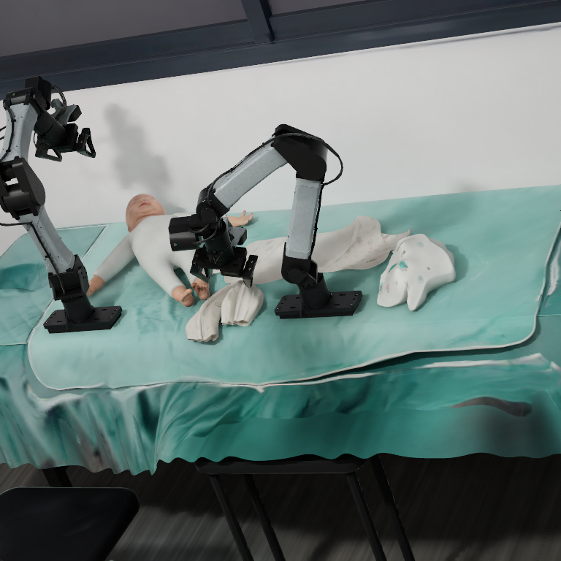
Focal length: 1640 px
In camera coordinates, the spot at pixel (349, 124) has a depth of 13 feet.
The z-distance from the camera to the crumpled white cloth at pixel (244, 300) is 12 feet.
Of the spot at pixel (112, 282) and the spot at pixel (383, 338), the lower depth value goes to the spot at pixel (383, 338).
